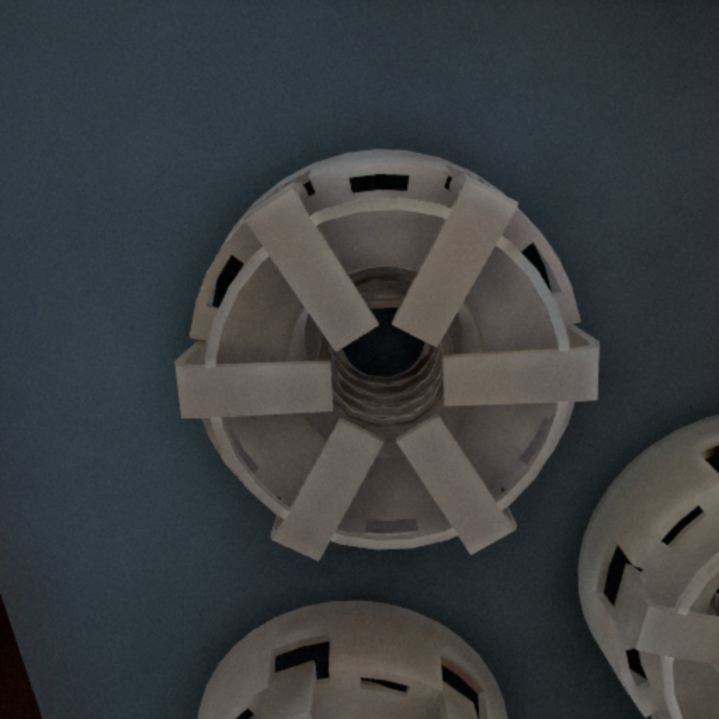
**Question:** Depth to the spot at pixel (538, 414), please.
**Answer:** About 132 millimeters.

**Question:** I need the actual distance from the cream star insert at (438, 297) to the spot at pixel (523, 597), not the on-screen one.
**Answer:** About 78 millimeters.

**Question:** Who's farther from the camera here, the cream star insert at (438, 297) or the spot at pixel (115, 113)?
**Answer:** The spot at pixel (115, 113).

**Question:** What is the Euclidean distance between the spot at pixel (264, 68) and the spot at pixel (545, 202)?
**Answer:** About 54 millimeters.

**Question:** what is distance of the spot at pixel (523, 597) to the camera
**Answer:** About 163 millimeters.

